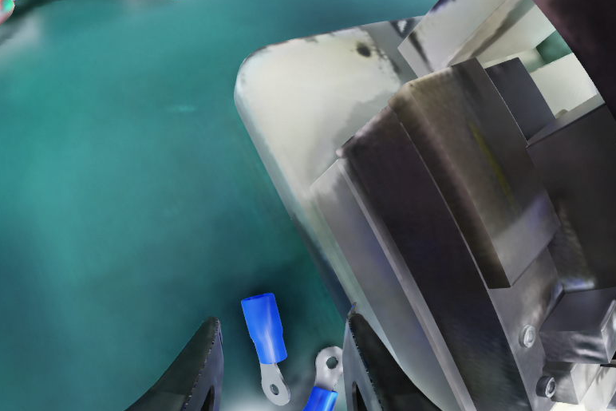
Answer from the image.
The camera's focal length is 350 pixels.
the point at [232, 302] left/right from fingers: left: 0.02 m
the point at [381, 268] horizontal side vs hand: right
depth at the loose blue connector at [269, 318]: 0.12 m
